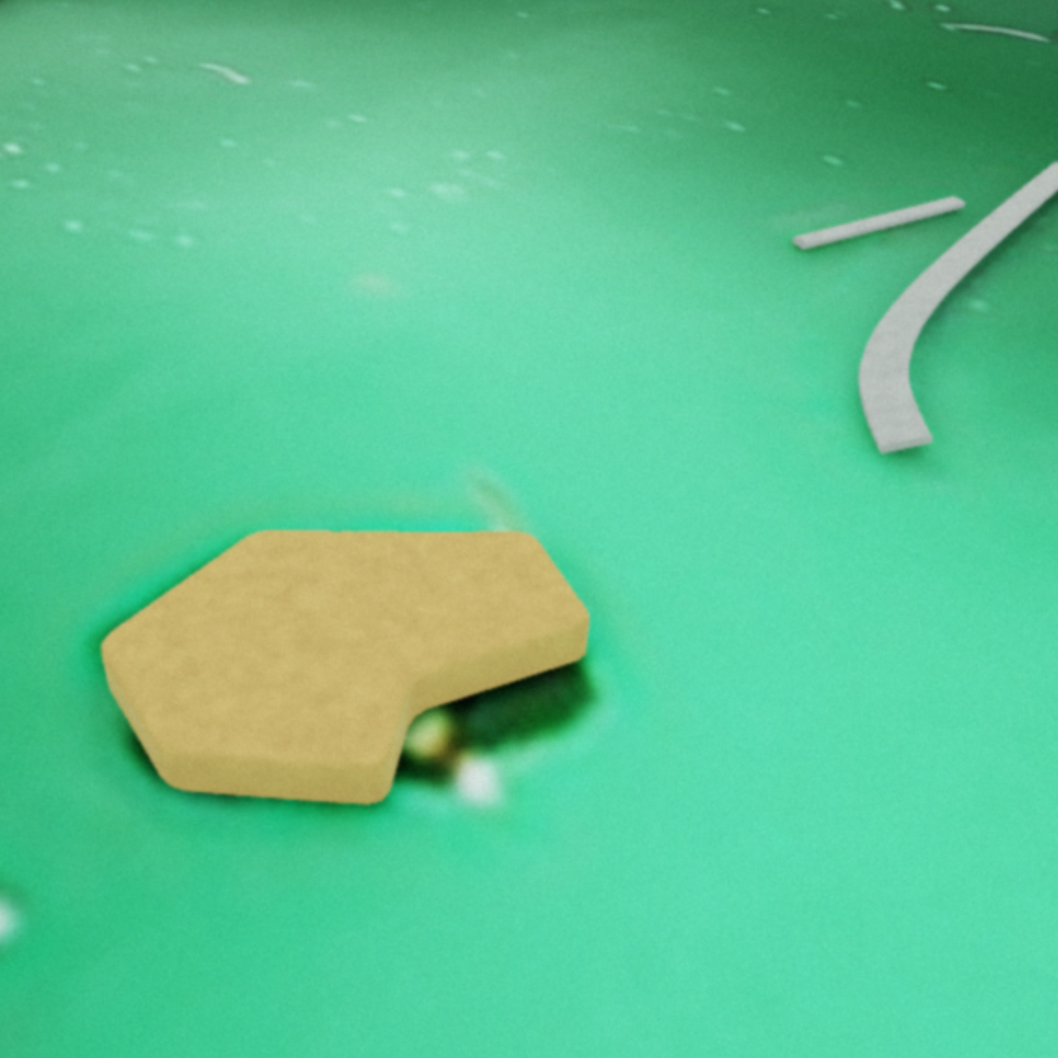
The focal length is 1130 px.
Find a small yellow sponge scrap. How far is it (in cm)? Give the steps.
Position in the image: (449, 618)
Edge pixels: (160, 776), (507, 532)
Size in pixels = √((507 − 160)² + (776 − 532)²) = 424 px
Actual size ≈ 5.4 cm
Distance = focal length × actual size ÷ size in pixels = 1130 × 5.4 ÷ 424 = 14.4 cm
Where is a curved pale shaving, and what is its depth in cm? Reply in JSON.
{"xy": [887, 378], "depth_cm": 19.5}
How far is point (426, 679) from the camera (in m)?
0.134
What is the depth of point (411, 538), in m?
0.153
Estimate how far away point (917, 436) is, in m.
0.180
